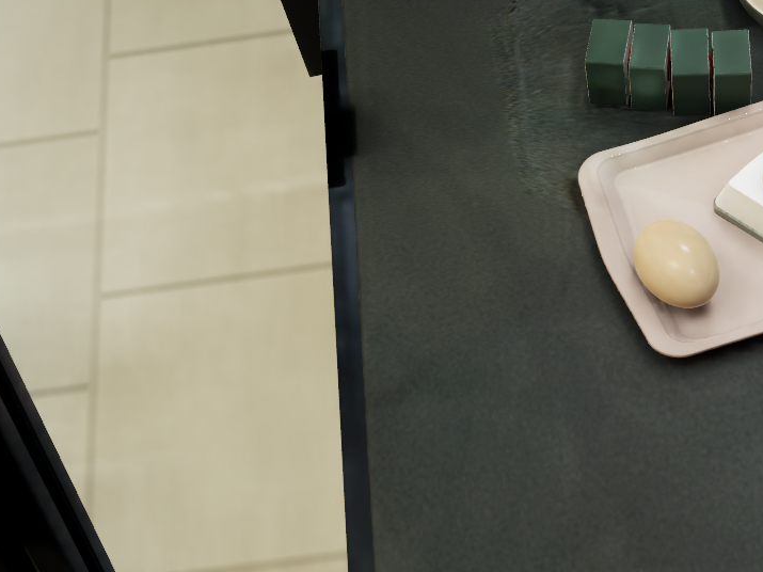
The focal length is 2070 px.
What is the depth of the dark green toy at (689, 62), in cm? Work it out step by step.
True span ~ 5.0 cm
Edge pixels: (688, 28), (692, 115)
Span in pixels = sqrt((692 - 688)**2 + (115 - 28)**2) = 87 px
Depth = focal length * true span / span in pixels = 2070 * 5.0 / 87 = 119.0 cm
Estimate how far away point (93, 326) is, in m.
2.130
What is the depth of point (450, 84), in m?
1.238
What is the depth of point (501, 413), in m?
1.089
